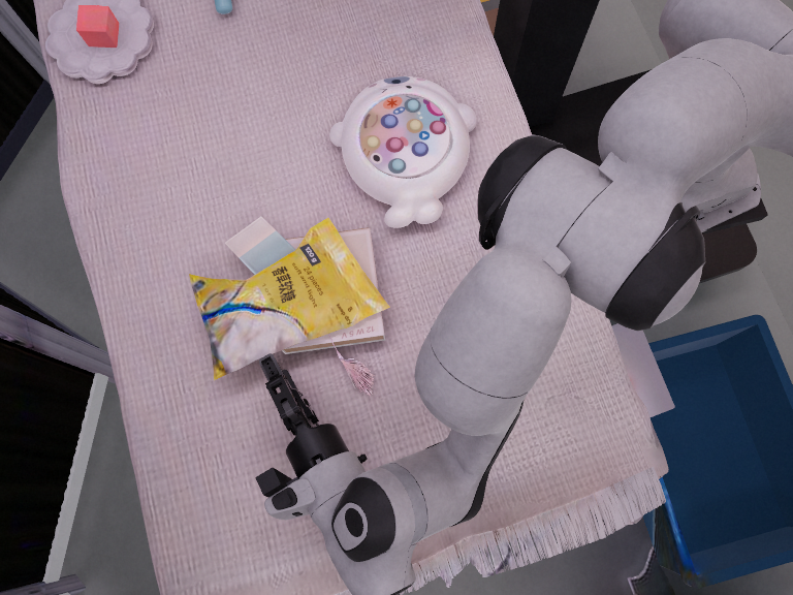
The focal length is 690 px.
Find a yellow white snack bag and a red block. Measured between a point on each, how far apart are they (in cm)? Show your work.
Yellow white snack bag: pixel (255, 322), depth ~ 98.6 cm
Red block: pixel (93, 23), depth ~ 114.0 cm
Offset across the image ~ 56.9 cm
Depth offset = 114.0 - 98.6 = 15.4 cm
Total distance = sqrt(offset across the image**2 + depth offset**2) = sqrt(56.9**2 + 15.4**2) = 58.9 cm
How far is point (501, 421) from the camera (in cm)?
66.4
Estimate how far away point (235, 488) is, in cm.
100.4
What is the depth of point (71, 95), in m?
1.174
